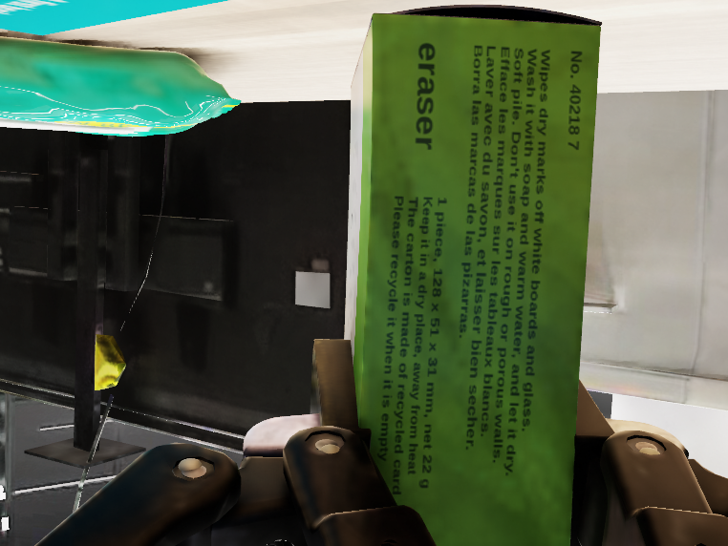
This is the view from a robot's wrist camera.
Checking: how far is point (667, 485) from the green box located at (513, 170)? 5.0 cm.
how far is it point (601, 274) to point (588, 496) 134.7 cm.
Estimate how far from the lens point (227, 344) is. 208.1 cm.
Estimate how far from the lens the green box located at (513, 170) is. 13.4 cm.
